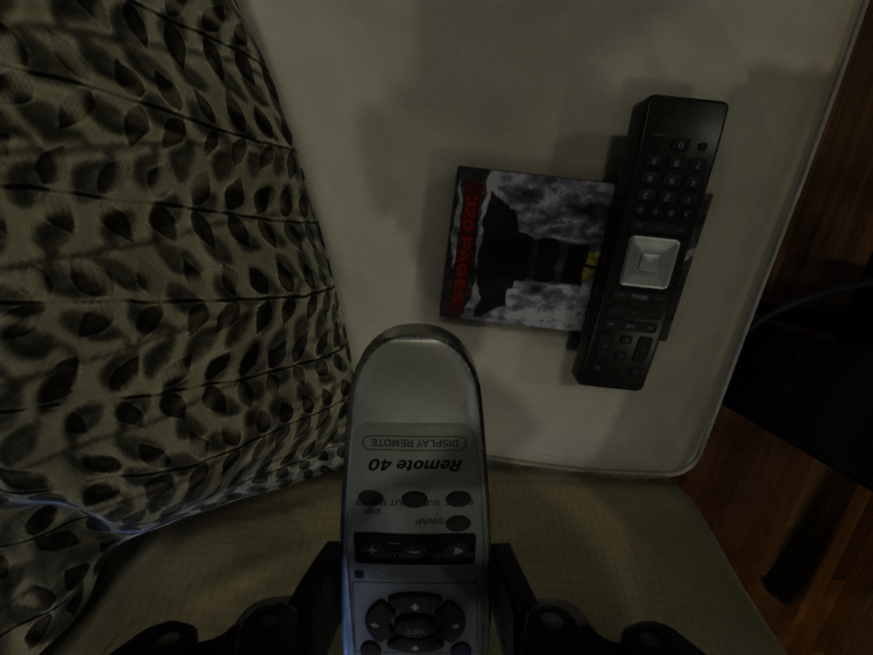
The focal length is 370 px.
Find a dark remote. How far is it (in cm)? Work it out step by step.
Pixel: (655, 228)
Opposite edges: (610, 388), (683, 96)
Size in pixels = sqrt((683 - 610)**2 + (388 - 96)**2) = 301 px
Physical size ~ 18.6 cm
Depth = focal length * physical size / size in pixels = 370 * 18.6 / 301 = 22.9 cm
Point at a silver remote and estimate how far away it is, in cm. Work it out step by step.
Pixel: (389, 573)
Opposite edges: (341, 489), (488, 489)
Size in pixels = 488 - 341 = 147 px
Physical size ~ 4.0 cm
Depth = focal length * physical size / size in pixels = 370 * 4.0 / 147 = 10.1 cm
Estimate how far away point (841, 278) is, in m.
0.85
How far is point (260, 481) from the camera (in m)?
0.28
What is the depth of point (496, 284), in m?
0.27
